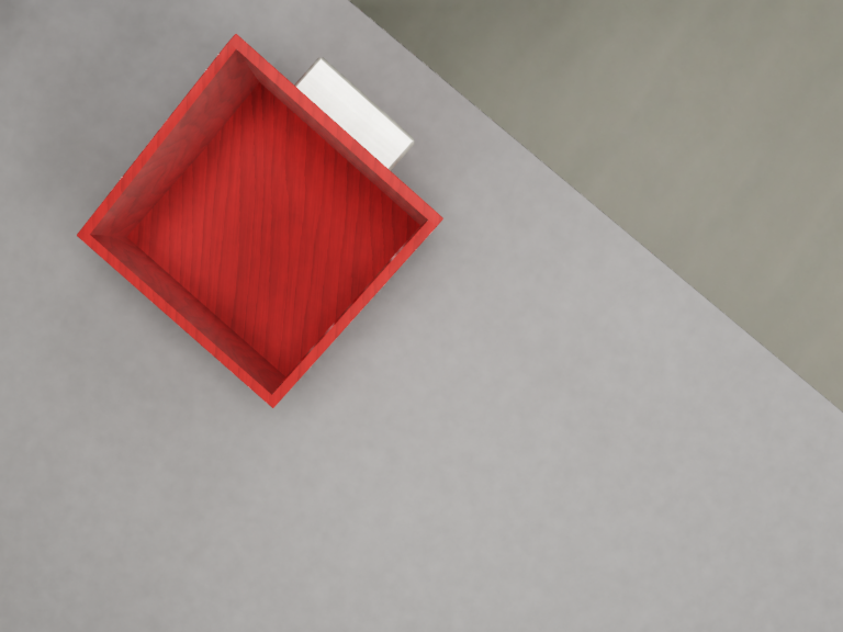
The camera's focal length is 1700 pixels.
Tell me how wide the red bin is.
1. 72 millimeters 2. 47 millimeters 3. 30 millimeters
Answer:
1. 72 millimeters
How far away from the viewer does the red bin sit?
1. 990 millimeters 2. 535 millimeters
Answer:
2. 535 millimeters
